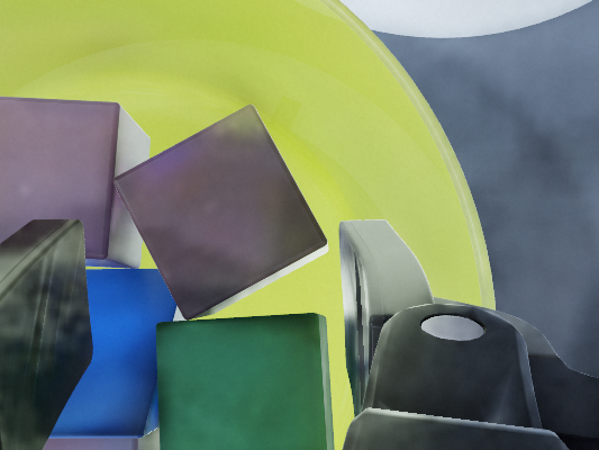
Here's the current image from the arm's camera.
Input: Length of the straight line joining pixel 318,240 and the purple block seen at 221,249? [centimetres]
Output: About 1.5 cm, straight-line.
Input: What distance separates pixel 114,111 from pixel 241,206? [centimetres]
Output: 2.6 cm or so.
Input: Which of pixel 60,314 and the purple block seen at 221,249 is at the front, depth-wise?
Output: Pixel 60,314 is closest.
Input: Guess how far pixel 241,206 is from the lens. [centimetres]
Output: The camera is 12.2 cm from pixel 241,206.
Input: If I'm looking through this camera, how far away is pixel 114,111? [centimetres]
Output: About 12.6 cm from the camera.
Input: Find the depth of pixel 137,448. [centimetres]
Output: 12.0 cm or so.
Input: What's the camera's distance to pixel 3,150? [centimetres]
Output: I'd estimate 12.5 cm.
